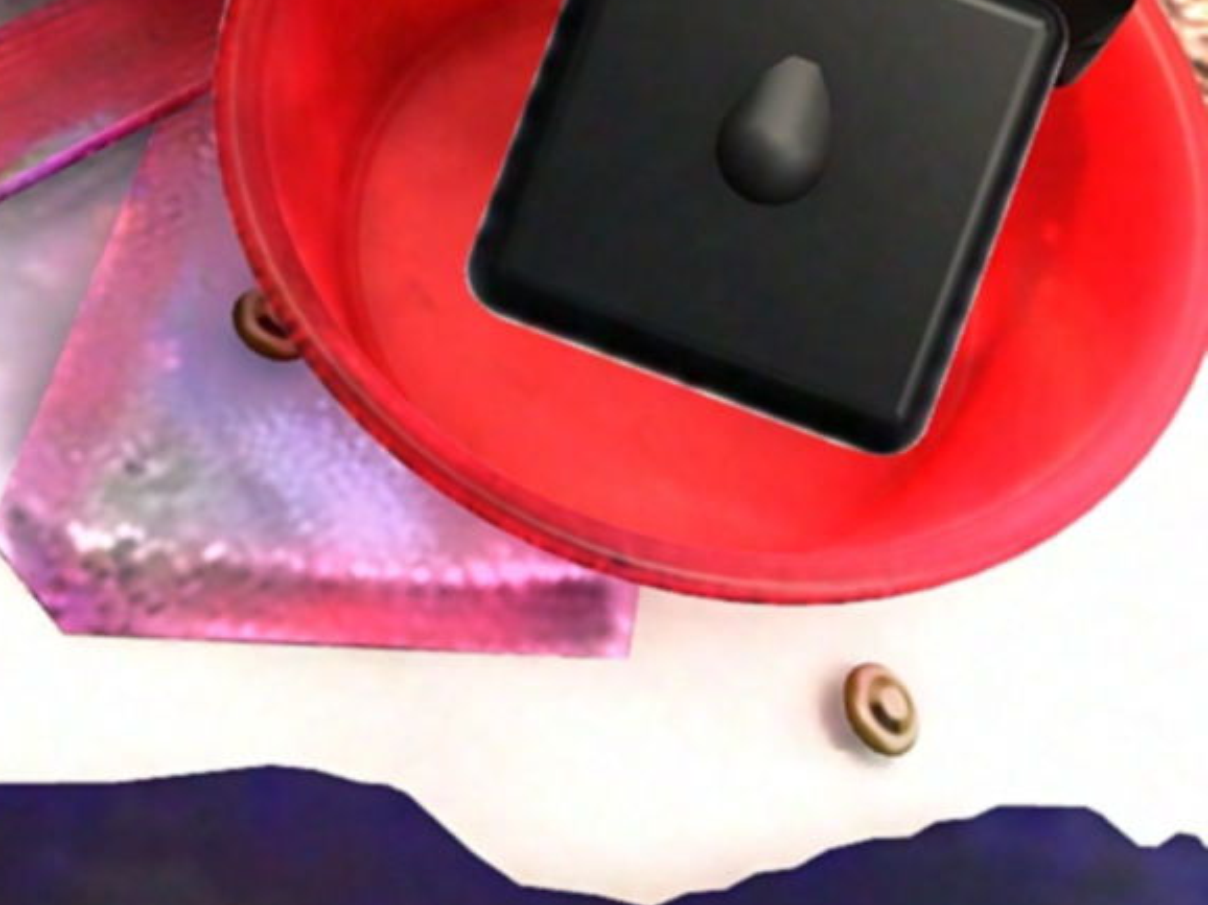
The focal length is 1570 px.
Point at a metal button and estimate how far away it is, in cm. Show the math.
Position in the image: (880, 694)
Edges: (858, 664), (903, 754)
Apparent span = √((903 - 858)² + (754 - 664)²) = 101 px
Actual span ≈ 1.5 cm
Depth = focal length × actual span / apparent span = 1570 × 1.5 / 101 = 23.3 cm
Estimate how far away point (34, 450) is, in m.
0.249
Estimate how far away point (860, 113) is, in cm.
13.1
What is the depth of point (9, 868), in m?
0.162
